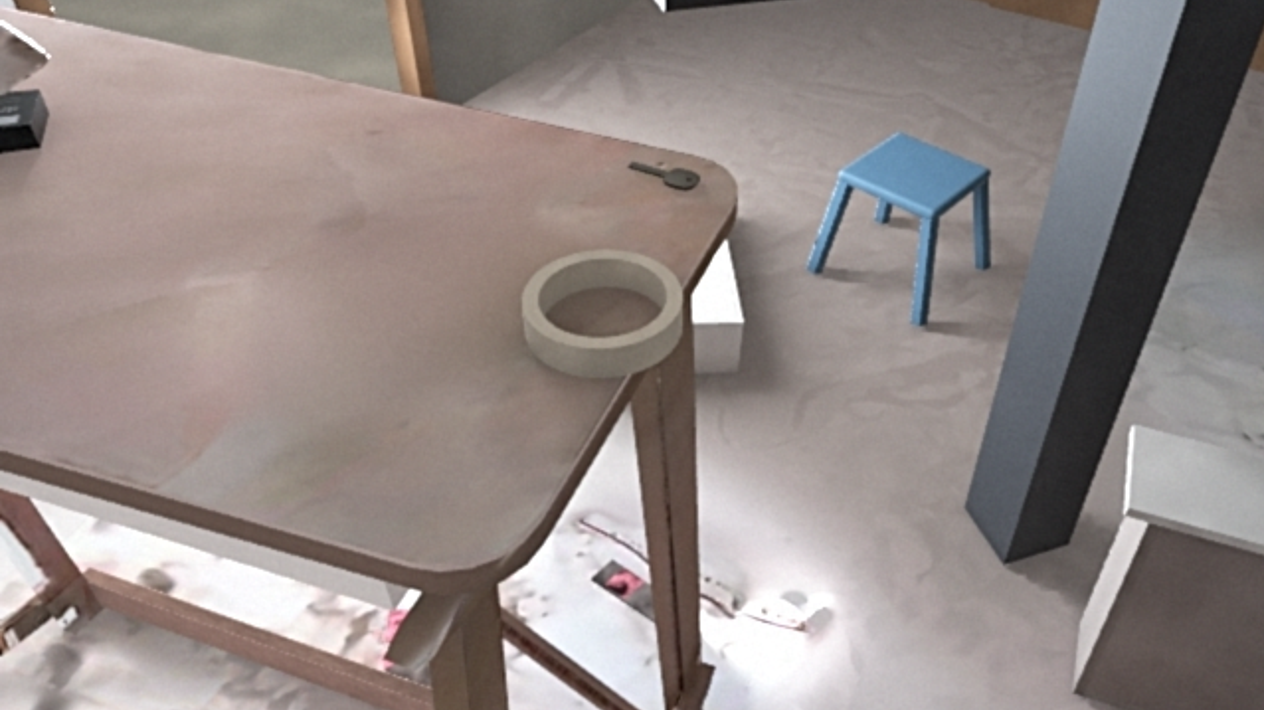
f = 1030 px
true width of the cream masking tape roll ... 9.0 centimeters
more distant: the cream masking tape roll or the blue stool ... The blue stool
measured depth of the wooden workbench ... 57.7 centimeters
